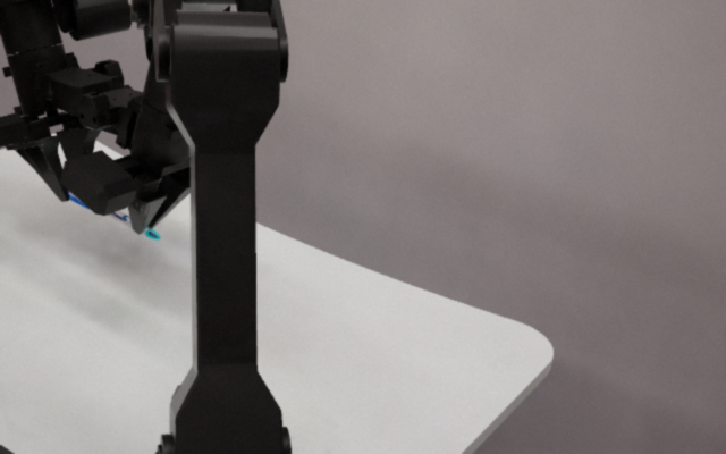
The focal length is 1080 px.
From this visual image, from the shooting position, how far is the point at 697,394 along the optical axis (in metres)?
1.361

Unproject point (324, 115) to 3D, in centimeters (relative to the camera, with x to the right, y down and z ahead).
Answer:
(-5.5, -16.2, 157.1)

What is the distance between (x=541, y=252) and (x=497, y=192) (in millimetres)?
99

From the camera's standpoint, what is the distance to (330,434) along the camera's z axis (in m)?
0.915

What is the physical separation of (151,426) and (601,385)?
0.735 metres

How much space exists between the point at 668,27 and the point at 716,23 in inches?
2.15

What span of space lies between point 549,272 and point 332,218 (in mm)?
359

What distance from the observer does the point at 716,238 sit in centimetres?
127.9

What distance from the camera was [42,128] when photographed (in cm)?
107.8

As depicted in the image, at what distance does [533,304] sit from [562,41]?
1.190 feet

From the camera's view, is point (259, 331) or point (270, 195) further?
point (270, 195)

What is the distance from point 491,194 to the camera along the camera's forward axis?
144.5 centimetres

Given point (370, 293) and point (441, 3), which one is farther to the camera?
point (441, 3)

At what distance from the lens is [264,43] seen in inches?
26.87

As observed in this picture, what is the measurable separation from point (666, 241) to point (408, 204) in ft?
1.235

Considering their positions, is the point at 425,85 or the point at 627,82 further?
the point at 425,85

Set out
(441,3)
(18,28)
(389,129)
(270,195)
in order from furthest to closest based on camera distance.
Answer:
(270,195) > (389,129) > (441,3) > (18,28)

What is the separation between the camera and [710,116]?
4.054 feet

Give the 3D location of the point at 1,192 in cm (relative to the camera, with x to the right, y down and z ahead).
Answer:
(-41.1, -3.9, 122.9)

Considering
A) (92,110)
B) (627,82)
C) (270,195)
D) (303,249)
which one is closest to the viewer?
(92,110)

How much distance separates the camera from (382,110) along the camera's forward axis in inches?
59.31

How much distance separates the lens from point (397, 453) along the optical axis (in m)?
0.902

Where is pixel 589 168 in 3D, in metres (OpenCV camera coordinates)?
(0.282, -0.073, 1.348)
